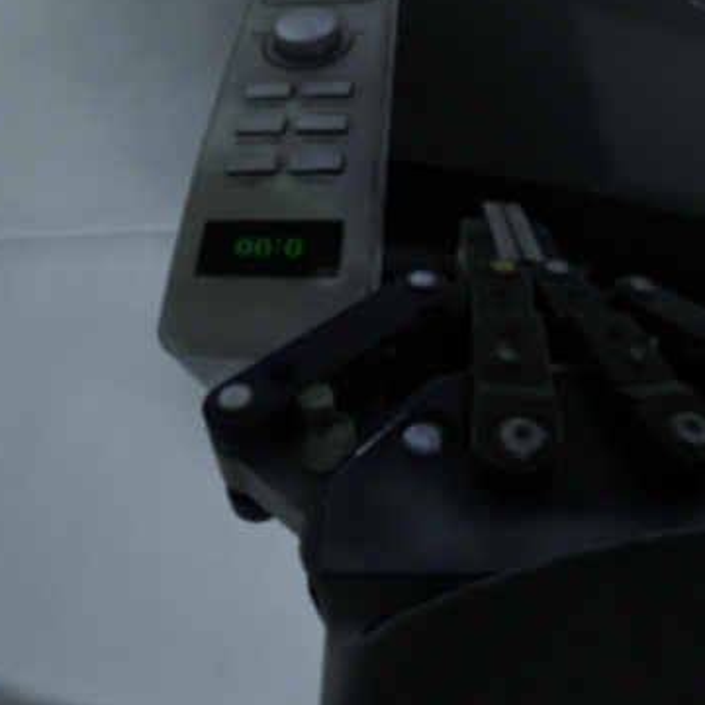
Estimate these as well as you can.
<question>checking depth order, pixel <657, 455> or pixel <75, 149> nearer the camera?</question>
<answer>pixel <657, 455></answer>
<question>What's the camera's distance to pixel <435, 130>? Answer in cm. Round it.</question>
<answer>19</answer>
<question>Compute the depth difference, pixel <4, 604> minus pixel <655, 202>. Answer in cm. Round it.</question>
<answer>28</answer>
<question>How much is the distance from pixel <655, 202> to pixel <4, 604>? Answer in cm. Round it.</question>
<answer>62</answer>
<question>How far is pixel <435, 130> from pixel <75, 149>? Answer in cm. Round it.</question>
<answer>41</answer>
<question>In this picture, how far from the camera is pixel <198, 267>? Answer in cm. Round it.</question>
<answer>21</answer>
